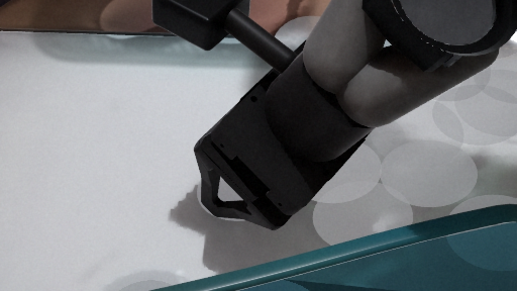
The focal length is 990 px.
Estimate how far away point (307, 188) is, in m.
0.54
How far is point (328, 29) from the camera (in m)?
0.50
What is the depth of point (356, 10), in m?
0.49
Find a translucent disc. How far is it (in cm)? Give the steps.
Location: (453, 179)
Edges: (394, 189), (477, 172)
Apparent span = √((477 − 394)² + (189 − 172)²) = 85 px
True span ≈ 5.5 cm
Distance = focal length × true span / apparent span = 990 × 5.5 / 85 = 64.1 cm
